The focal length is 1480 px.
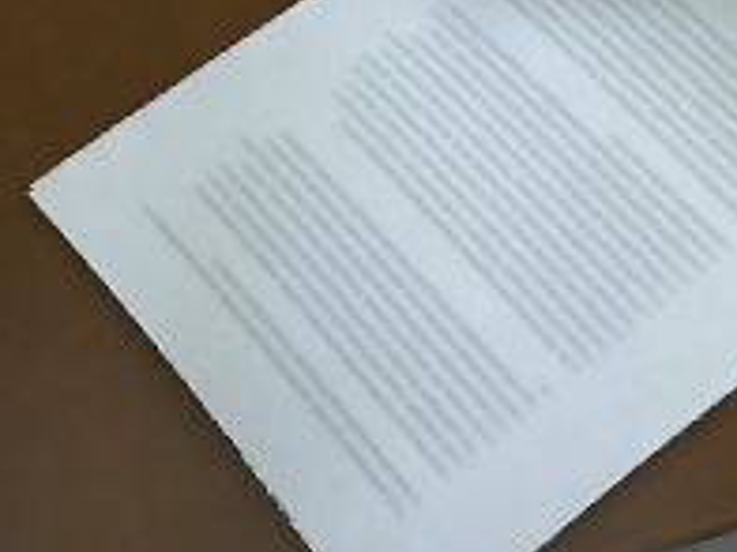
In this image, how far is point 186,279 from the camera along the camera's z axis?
0.522 meters

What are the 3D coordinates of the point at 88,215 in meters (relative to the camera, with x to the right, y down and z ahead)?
(-0.102, -0.021, 0.530)

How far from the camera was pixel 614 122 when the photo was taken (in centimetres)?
54.5

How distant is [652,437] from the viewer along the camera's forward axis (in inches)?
19.90

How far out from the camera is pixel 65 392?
1.680ft

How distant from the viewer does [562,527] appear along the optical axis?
495mm

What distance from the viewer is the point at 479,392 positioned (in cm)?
51.0

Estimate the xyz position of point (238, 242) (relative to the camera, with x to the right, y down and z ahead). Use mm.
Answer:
(-47, -12, 527)

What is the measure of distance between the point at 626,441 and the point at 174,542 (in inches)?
5.97

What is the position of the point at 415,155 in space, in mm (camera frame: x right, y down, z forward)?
(16, -44, 540)

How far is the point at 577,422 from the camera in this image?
50.7 centimetres

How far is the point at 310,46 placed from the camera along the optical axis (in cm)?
55.5

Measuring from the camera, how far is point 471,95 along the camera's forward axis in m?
0.549
